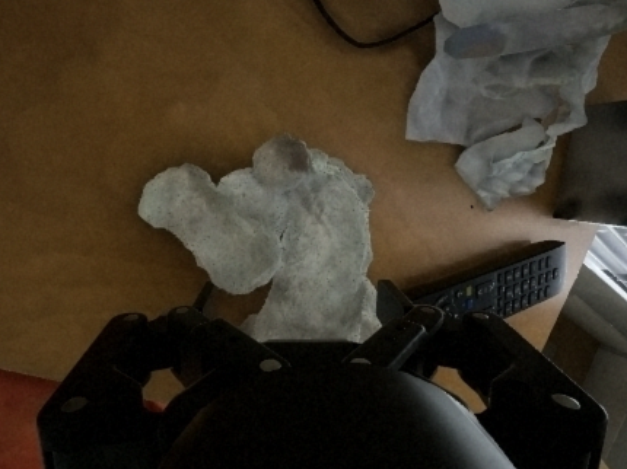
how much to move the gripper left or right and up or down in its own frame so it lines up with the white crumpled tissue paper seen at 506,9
12.1cm to the right / 15.9cm up
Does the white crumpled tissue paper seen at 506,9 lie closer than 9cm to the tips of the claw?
no
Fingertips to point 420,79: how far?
about 16.8cm
